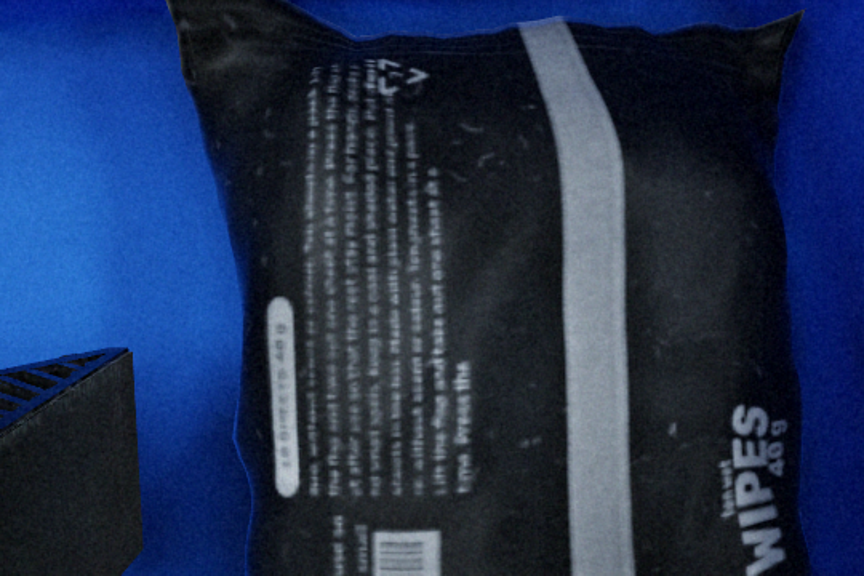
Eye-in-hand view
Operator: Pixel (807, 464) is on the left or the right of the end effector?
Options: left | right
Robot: right
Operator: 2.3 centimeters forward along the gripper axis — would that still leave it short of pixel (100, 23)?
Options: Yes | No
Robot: No
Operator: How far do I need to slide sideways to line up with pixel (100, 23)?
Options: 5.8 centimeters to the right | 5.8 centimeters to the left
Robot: 5.8 centimeters to the left
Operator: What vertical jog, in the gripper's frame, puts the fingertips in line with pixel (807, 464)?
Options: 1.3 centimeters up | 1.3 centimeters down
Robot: 1.3 centimeters down
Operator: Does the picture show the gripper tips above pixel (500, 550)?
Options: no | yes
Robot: yes
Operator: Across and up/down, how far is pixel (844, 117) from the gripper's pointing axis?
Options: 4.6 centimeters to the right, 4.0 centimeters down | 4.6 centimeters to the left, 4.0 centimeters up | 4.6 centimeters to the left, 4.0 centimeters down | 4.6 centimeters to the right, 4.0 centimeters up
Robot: 4.6 centimeters to the right, 4.0 centimeters up
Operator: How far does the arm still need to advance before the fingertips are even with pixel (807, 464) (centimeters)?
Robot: 1.2 centimeters.
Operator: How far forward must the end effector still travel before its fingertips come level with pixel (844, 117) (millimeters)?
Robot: 6 millimeters.
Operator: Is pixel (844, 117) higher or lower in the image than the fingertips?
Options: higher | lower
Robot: higher
